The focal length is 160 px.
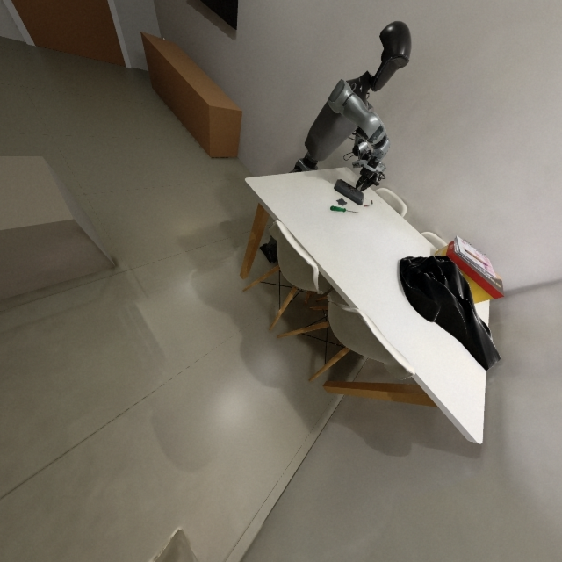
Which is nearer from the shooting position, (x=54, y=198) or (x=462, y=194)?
(x=54, y=198)

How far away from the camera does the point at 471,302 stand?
0.700 meters

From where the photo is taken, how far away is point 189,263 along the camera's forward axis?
1231 millimetres

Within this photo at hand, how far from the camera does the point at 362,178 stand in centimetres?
86.4

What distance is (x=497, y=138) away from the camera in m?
0.758

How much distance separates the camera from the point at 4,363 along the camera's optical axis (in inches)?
28.49

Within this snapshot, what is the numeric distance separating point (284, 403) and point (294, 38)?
96.68 inches

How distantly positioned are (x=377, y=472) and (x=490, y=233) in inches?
50.15

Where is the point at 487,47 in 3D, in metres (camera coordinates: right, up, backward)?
(0.865, 0.976, -0.688)

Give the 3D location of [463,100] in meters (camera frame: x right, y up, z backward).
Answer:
(0.865, 0.857, -0.780)

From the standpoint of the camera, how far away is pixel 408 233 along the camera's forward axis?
98.3 centimetres

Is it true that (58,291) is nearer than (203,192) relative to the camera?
Yes

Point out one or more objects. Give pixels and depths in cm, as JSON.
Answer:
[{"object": "chair", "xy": [368, 334], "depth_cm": 57.2}, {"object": "shoe box lid", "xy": [492, 286], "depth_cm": 76.4}, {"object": "black garment", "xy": [450, 294], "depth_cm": 62.2}, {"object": "spiral notebook", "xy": [489, 269], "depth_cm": 80.8}]

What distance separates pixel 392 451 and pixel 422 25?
6.221 feet

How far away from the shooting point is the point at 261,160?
1.865m

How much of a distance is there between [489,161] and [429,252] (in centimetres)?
46.8

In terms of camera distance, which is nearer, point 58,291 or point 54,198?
point 54,198

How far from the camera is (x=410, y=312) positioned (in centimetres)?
63.6
